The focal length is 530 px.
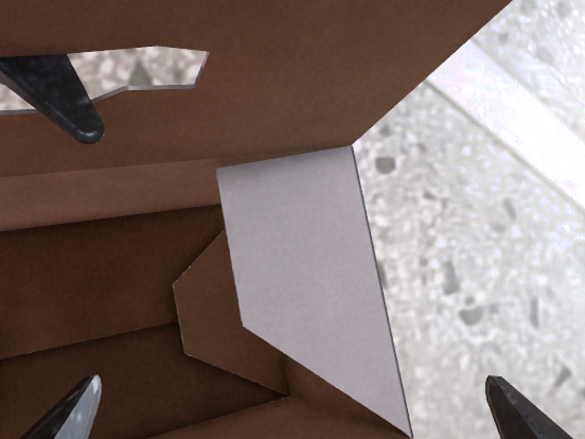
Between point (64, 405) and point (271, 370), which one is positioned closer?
point (64, 405)

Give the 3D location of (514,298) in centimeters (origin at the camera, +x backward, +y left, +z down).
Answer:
(-53.3, -21.9, 7.8)

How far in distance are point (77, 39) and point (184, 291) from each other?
0.242 meters

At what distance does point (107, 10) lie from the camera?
137 mm

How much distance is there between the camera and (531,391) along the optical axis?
52.2cm

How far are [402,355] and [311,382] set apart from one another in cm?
12.4

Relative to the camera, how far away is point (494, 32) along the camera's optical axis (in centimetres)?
58.3

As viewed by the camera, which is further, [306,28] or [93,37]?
[306,28]

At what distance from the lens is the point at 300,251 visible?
268 mm

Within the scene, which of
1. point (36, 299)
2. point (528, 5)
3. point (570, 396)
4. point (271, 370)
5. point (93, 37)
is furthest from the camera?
point (528, 5)

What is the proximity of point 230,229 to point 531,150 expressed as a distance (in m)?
0.435

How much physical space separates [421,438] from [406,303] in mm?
115

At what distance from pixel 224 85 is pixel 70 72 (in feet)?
0.178

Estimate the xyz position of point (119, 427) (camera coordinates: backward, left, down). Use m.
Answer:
(-0.358, 0.117, 0.141)

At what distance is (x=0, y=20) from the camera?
0.130 metres

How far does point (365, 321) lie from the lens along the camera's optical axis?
0.274 meters

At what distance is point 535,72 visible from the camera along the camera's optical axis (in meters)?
0.600

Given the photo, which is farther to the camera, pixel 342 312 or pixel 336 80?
pixel 342 312

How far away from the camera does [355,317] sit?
10.74 inches

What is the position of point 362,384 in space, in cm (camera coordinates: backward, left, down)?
(-26.9, -3.5, 8.3)

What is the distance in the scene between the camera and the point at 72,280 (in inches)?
14.06

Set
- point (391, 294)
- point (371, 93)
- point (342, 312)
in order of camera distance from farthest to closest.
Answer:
point (391, 294) > point (342, 312) > point (371, 93)

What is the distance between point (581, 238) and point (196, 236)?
1.409 ft
